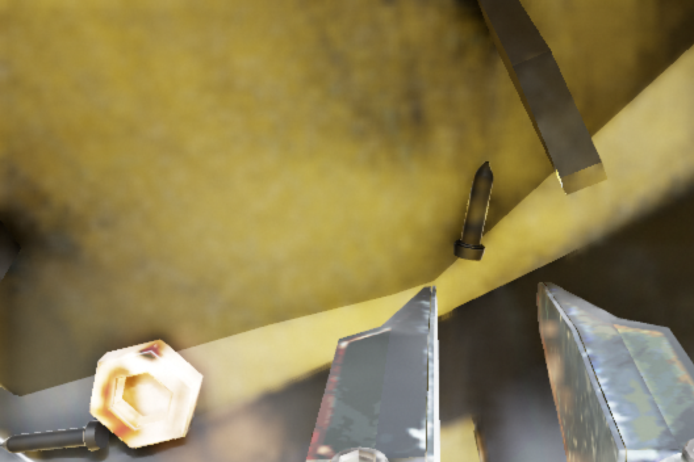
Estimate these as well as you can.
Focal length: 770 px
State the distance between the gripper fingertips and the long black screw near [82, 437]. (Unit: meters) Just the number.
0.116
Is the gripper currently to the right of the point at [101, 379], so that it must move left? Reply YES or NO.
YES.
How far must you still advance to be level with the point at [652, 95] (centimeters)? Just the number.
5.4
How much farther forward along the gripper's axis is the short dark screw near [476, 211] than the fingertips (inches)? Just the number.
1.7
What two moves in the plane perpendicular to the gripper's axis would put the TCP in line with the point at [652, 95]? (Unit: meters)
right: 0.040; up: 0.027
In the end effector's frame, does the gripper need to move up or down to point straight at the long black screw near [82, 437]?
down
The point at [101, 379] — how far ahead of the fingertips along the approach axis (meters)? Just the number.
0.039
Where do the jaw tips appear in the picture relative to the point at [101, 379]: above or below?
Above.
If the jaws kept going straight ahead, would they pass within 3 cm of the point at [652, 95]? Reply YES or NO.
NO.
